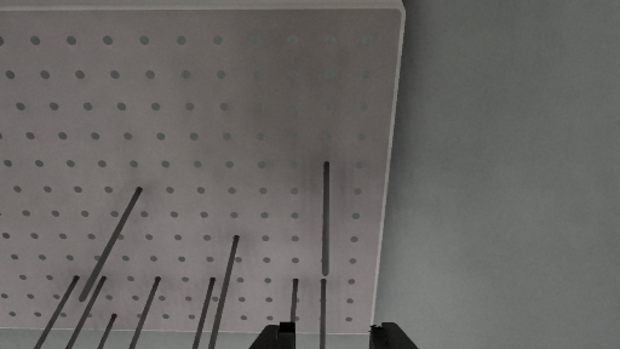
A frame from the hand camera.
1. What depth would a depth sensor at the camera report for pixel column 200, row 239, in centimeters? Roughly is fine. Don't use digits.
eighteen centimetres
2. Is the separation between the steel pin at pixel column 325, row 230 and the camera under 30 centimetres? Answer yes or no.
yes
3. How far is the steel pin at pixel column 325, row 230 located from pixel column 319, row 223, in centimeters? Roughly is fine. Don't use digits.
four centimetres
